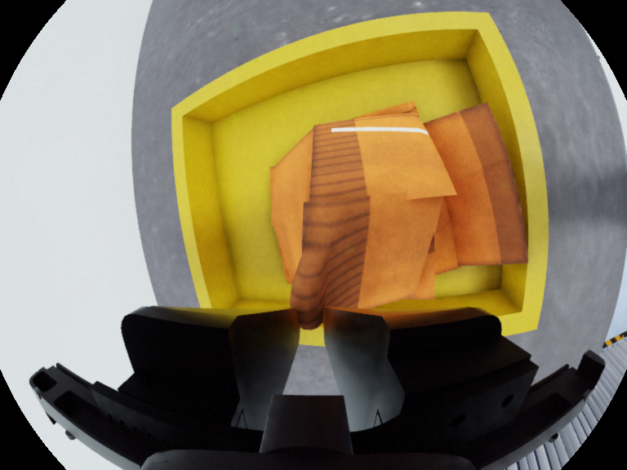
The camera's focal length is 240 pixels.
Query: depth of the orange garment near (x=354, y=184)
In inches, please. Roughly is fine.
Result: Roughly 5 in.
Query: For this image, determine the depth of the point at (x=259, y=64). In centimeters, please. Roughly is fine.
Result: 18 cm.
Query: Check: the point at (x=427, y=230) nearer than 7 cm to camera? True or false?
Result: false
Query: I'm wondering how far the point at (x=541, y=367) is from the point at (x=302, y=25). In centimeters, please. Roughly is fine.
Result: Roughly 54 cm in a straight line.
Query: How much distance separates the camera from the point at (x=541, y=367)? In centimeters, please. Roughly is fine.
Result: Estimated at 17 cm.
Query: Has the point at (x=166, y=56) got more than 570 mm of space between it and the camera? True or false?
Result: false
